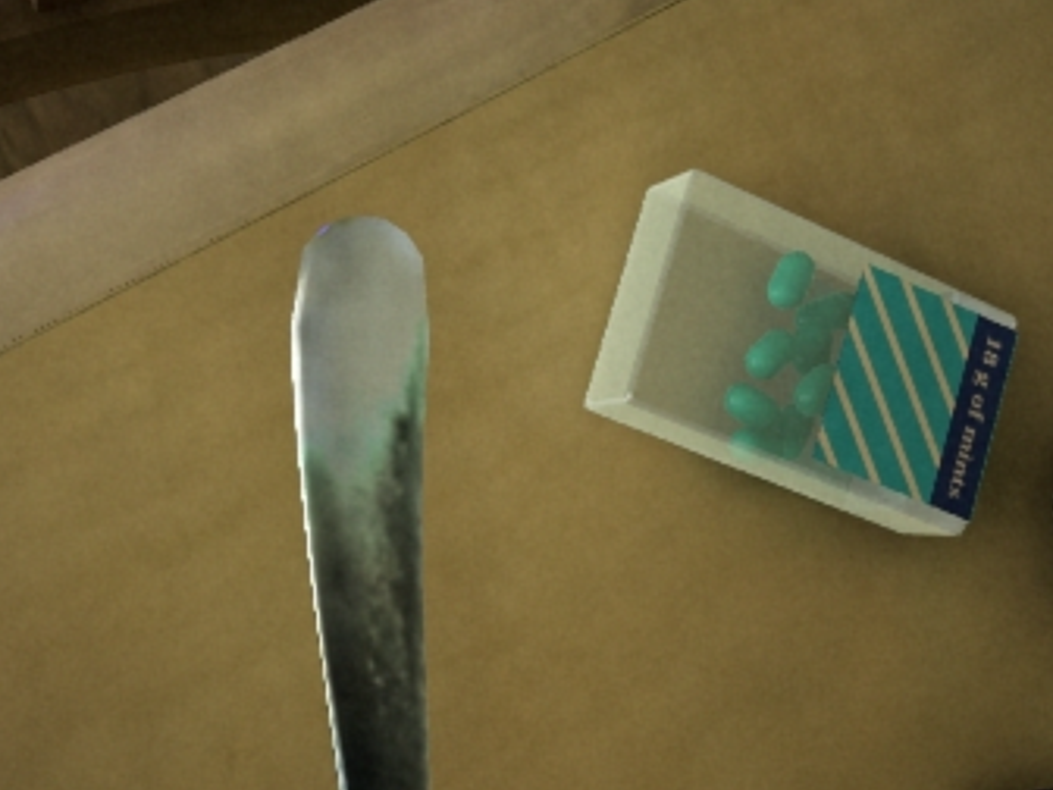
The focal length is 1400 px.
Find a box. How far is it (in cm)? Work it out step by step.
Pixel: (875, 431)
Opposite edges: (620, 281), (993, 428)
Apparent size = √((993 - 620)² + (428 - 281)²) = 401 px
Actual size ≈ 7.4 cm
Depth = focal length · actual size / apparent size = 1400 · 7.4 / 401 = 25.8 cm
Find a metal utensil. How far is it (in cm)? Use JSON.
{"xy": [383, 396], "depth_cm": 12.3}
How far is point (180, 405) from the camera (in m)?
0.224
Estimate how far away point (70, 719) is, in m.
0.217
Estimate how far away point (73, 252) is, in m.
0.219
